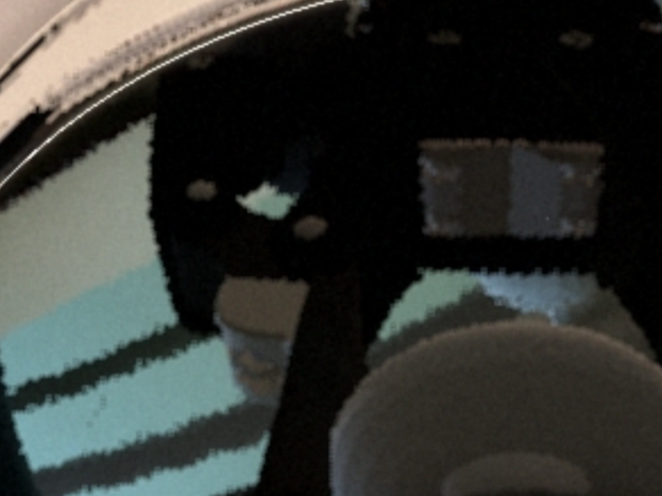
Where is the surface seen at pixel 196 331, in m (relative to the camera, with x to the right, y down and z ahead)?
(-0.012, 0.007, 0.149)

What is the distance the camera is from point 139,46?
13.7 cm

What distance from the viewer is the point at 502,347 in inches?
5.75

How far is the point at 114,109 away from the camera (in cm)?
13.9

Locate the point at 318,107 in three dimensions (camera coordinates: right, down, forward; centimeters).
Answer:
(-0.1, -1.1, 13.6)

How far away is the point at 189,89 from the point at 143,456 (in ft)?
0.13

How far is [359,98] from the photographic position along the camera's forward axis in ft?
0.45

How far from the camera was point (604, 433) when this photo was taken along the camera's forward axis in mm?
151

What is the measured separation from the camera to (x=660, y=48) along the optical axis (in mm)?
132

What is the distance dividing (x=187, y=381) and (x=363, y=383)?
0.02m

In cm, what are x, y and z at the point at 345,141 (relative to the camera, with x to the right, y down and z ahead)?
(0.1, -0.9, 13.8)

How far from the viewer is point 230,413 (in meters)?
0.15

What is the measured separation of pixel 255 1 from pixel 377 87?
1.2 cm

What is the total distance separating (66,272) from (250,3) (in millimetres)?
31

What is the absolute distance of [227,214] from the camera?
0.14 metres

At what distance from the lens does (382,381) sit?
0.15 metres

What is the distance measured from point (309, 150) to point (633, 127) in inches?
1.05
